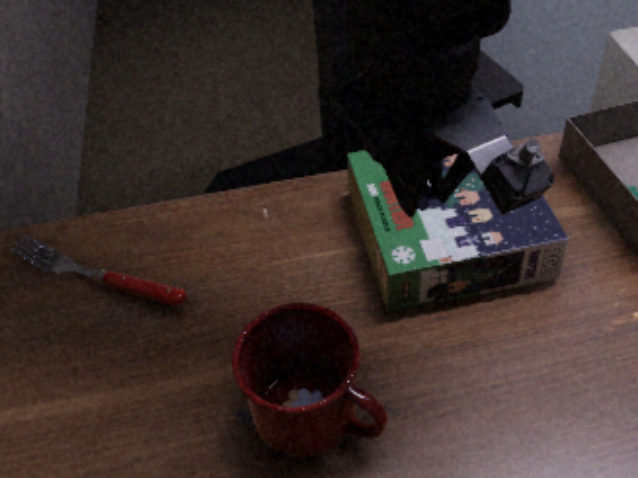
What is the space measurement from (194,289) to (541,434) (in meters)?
0.321

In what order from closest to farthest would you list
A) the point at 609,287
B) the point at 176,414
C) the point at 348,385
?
the point at 348,385 < the point at 176,414 < the point at 609,287

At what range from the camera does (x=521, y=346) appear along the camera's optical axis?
0.616m

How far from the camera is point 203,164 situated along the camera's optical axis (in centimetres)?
210.2

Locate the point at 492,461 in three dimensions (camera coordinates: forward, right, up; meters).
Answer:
(0.553, 0.128, -0.163)

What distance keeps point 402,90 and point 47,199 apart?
1536mm

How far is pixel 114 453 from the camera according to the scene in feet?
1.895

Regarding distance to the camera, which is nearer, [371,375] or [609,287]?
[371,375]

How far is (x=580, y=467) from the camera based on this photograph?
0.546m

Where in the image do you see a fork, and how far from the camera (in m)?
(137,287), 0.668 m

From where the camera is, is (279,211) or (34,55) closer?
(279,211)

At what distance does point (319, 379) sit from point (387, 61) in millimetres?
303

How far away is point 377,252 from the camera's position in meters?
0.643

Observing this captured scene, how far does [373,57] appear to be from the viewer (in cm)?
39.9

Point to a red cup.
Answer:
(274, 354)

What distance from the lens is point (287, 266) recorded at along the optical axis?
27.20 inches

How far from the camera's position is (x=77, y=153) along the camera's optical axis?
6.877 ft

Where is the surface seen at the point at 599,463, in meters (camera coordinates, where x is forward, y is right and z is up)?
(0.547, 0.204, -0.162)

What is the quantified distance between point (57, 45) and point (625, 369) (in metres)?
1.896
